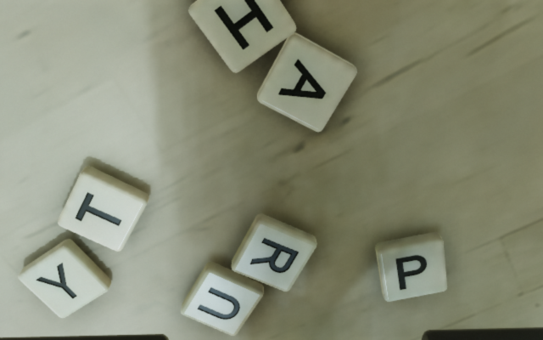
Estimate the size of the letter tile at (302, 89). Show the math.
True size ≈ 1.9 cm
Edge pixels: (287, 117), (325, 48)
Size in pixels = √((325 − 287)² + (117 − 48)²) = 79 px
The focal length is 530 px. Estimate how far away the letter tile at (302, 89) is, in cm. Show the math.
Depth = focal length × true size ÷ size in pixels = 530 × 1.9 ÷ 79 = 12.7 cm
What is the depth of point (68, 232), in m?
0.151
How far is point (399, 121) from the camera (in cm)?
14.0
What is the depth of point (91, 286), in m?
0.153
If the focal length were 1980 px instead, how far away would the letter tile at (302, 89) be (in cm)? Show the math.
Depth = focal length × true size ÷ size in pixels = 1980 × 1.9 ÷ 79 = 47.6 cm
